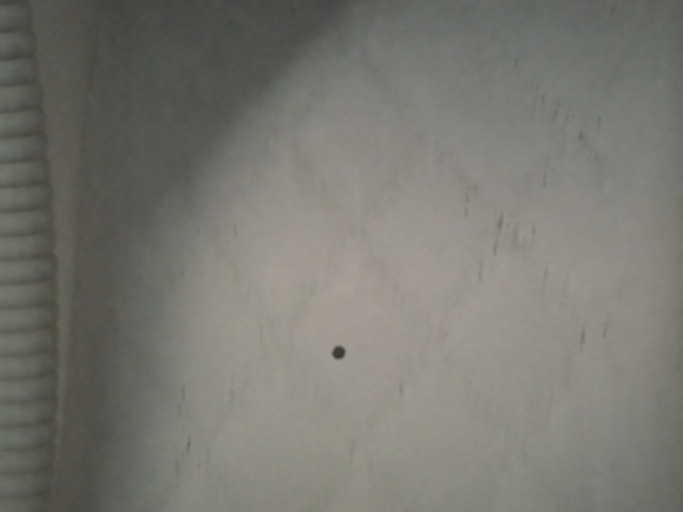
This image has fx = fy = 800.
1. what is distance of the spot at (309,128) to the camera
Approximately 0.101 m
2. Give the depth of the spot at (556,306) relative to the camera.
Approximately 0.094 m
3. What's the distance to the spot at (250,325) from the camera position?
Approximately 0.094 m
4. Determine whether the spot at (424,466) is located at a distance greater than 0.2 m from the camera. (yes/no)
No
